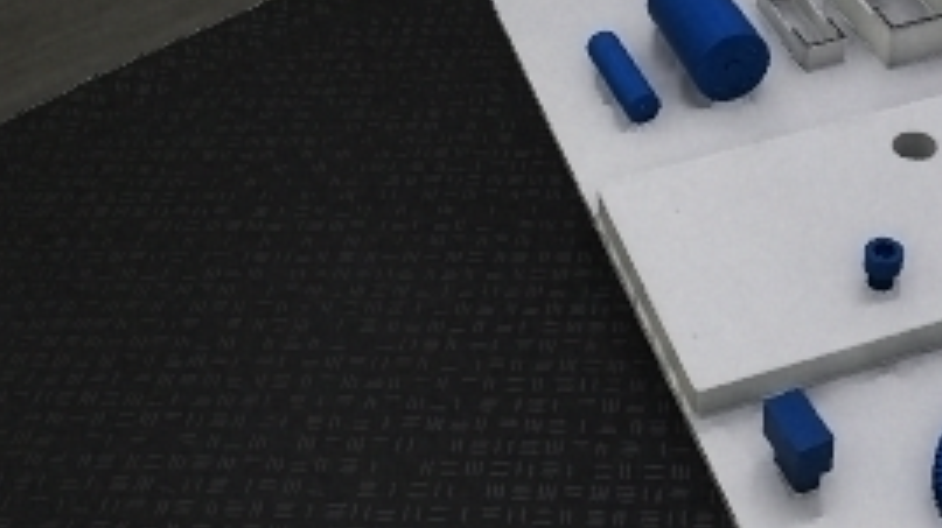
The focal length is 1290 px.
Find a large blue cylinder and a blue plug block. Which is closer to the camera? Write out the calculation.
Large blue cylinder: at (712, 40), depth ≈ 51.2 cm
Blue plug block: at (803, 459), depth ≈ 37.4 cm
Compare the depths: 37.4 < 51.2
Closer to the camera: blue plug block
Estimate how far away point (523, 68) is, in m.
0.562
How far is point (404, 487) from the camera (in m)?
0.411
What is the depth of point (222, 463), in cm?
42.3
